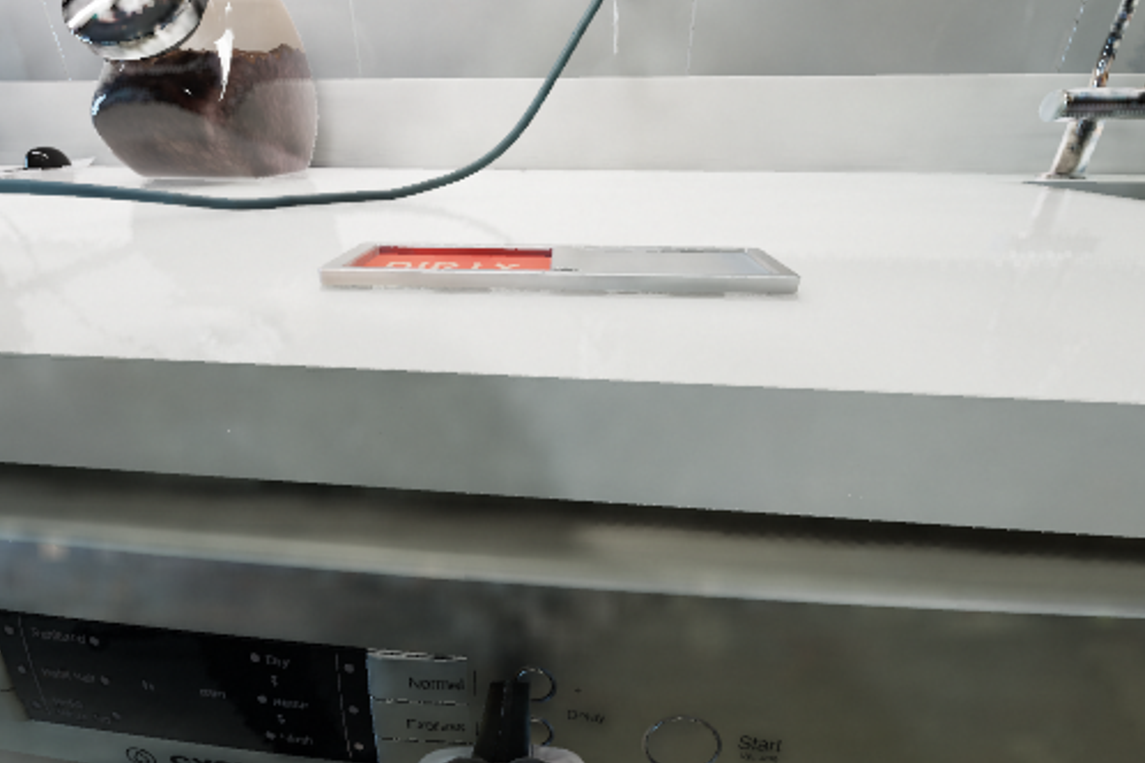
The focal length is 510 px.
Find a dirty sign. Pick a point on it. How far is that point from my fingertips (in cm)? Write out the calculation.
Where the fingertips would meet: pixel (510, 720), depth ≈ 13.9 cm
Dirty sign: pixel (617, 263), depth ≈ 20.5 cm
Ahead = object depth − fingertip depth = 20.5 − 13.9 = 6.6 cm
Right of the fingertips ≈ 3.9 cm
Down from the fingertips ≈ -13.7 cm
Total distance = √(ahead² + right² + down²) = √(6.6² + 3.9² + (-13.7)²) = 15.7 cm
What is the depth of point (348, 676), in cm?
14.9
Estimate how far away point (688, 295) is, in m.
0.187
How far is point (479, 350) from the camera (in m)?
0.143
